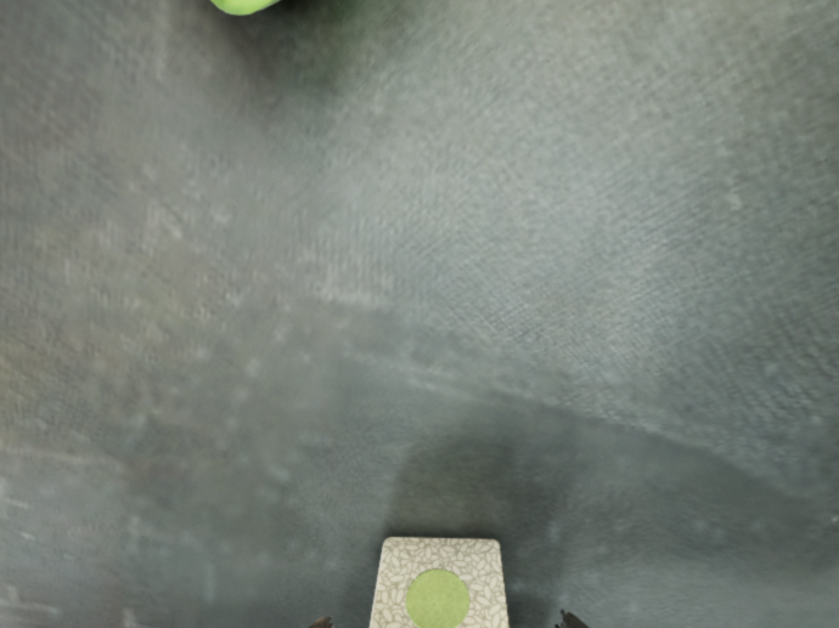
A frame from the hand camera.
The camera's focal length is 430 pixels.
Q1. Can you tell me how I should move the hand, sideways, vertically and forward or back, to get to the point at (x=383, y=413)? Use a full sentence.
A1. Move the gripper 0.6 in to the left, 2.3 in up and 0.3 in forward.

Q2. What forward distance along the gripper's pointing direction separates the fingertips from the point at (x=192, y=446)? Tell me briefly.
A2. 0.5 in more.

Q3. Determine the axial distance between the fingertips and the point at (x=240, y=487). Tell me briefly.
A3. Something like 0.6 in.

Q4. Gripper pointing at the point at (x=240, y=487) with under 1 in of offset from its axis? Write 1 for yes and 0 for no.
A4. 0

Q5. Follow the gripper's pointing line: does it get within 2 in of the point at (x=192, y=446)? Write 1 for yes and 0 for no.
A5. 0

